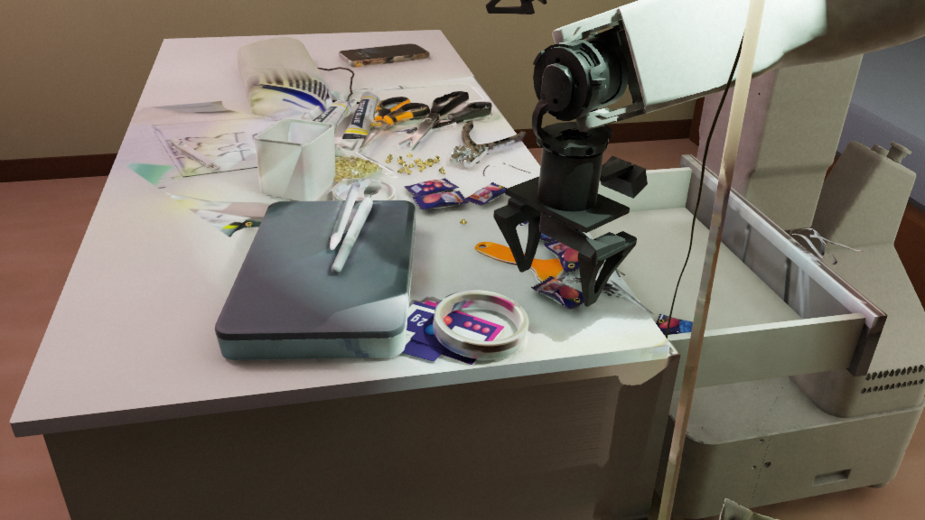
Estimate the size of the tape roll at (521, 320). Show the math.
Physical size ≈ 9.0 cm
Edge pixels: (433, 318), (527, 330)
Apparent size = √((527 − 433)² + (330 − 318)²) = 95 px
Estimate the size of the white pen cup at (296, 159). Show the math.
Physical size ≈ 10.3 cm
Edge pixels: (256, 159), (335, 159)
Apparent size = 335 − 256 = 79 px
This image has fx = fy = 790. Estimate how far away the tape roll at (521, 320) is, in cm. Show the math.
Distance from the camera = focal length × physical size ÷ apparent size = 790 × 9.0 ÷ 95 = 74.8 cm
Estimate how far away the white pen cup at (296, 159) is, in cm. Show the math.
Distance from the camera = focal length × physical size ÷ apparent size = 790 × 10.3 ÷ 79 = 103.0 cm
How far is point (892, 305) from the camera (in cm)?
144.9
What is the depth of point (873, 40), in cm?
65.3
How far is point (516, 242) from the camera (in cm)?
81.0
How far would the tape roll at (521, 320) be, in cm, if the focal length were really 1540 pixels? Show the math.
Distance from the camera = focal length × physical size ÷ apparent size = 1540 × 9.0 ÷ 95 = 145.9 cm
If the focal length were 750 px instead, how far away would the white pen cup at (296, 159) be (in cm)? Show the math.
Distance from the camera = focal length × physical size ÷ apparent size = 750 × 10.3 ÷ 79 = 97.8 cm
